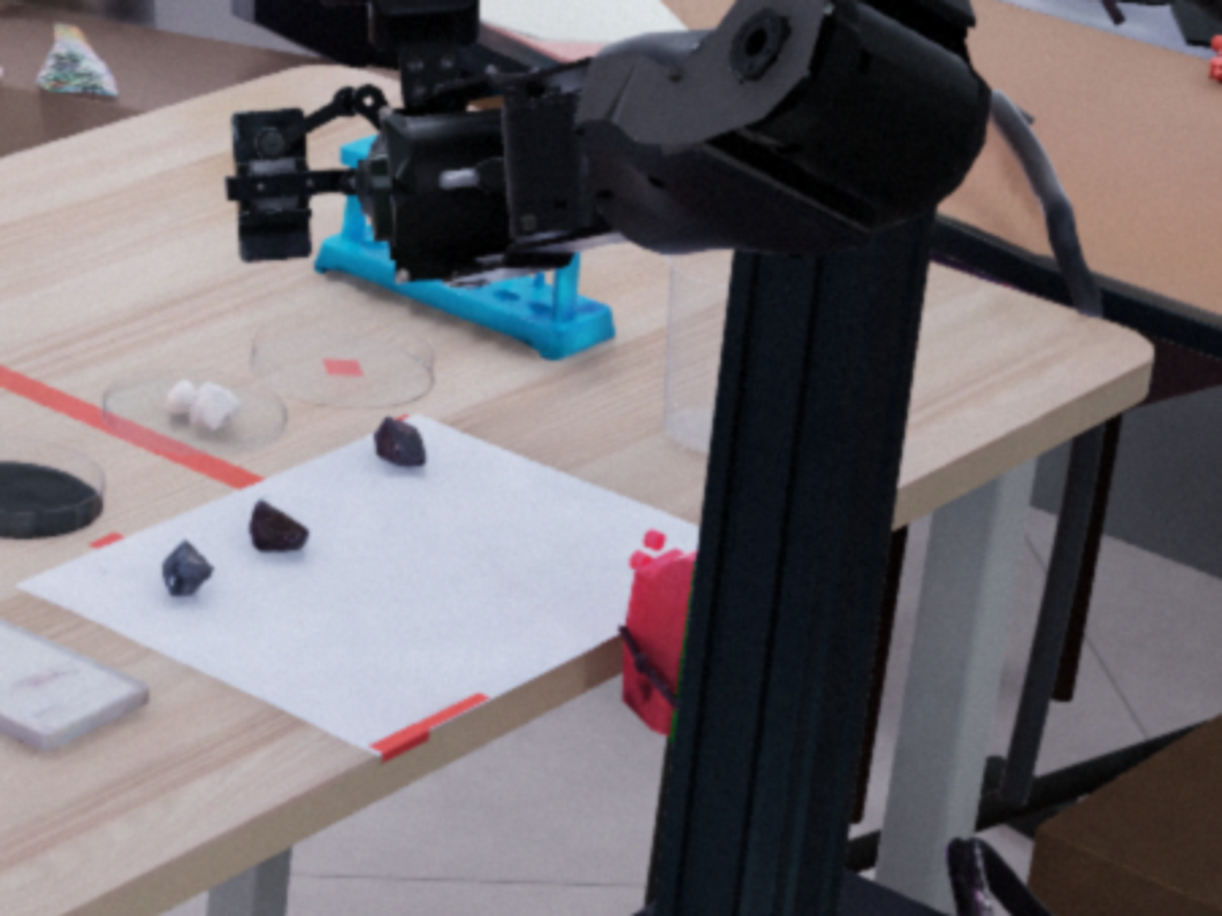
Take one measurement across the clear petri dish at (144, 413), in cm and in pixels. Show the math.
True size ≈ 9.7 cm
Edge pixels: (98, 411), (287, 411)
Apparent size = 287 - 98 = 189 px
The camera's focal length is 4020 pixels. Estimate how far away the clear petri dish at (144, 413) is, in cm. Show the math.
Distance from the camera = focal length * true size / apparent size = 4020 * 9.7 / 189 = 206.3 cm
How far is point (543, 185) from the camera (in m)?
1.427
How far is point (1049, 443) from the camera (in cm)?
210.8
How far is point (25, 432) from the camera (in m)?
1.971
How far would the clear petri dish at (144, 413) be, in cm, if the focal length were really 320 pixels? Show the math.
Distance from the camera = focal length * true size / apparent size = 320 * 9.7 / 189 = 16.4 cm
